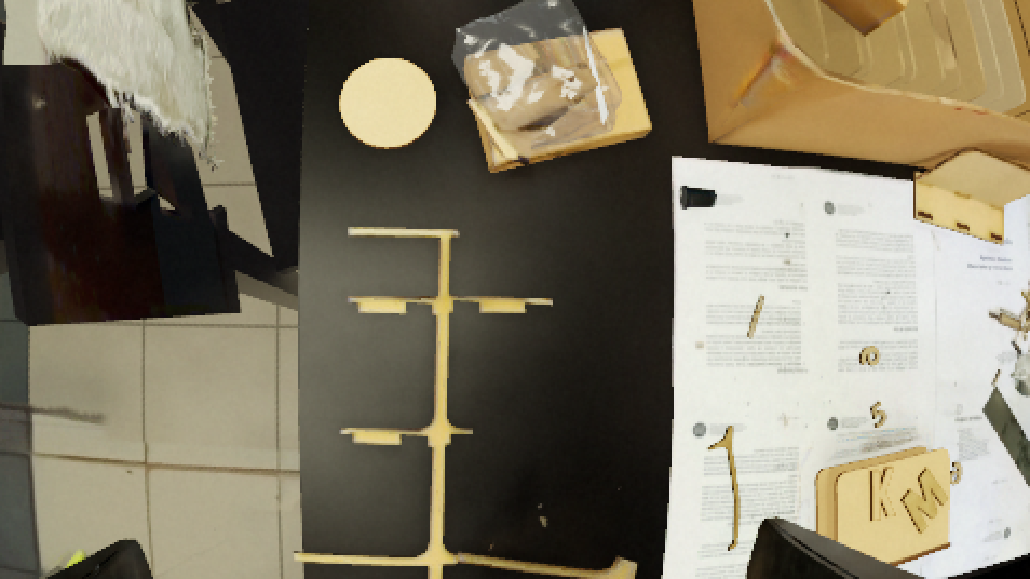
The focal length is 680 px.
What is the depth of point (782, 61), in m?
0.28
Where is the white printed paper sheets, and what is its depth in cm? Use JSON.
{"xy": [776, 234], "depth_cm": 38.5}
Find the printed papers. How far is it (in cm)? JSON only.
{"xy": [1022, 515], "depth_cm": 37.0}
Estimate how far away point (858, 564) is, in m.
0.07
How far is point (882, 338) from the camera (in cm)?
38.0
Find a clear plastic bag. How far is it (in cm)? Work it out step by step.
Pixel: (519, 100)
Endpoints: (469, 105), (600, 51)
Size in pixels = √((600 - 469)² + (105 - 51)²) = 142 px
Physical size ≈ 7.2 cm
Depth = focal length × physical size / size in pixels = 680 × 7.2 / 142 = 34.5 cm
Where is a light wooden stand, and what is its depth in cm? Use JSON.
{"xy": [944, 193], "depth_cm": 39.0}
